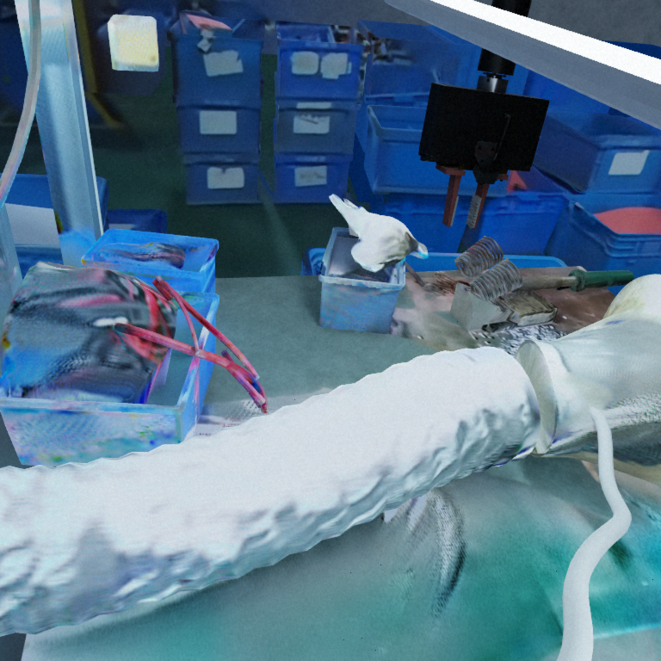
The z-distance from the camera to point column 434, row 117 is 72.1 centimetres.
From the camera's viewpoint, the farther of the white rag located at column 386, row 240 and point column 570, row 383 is the white rag located at column 386, row 240.
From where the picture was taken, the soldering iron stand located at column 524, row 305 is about 78.8 centimetres away.
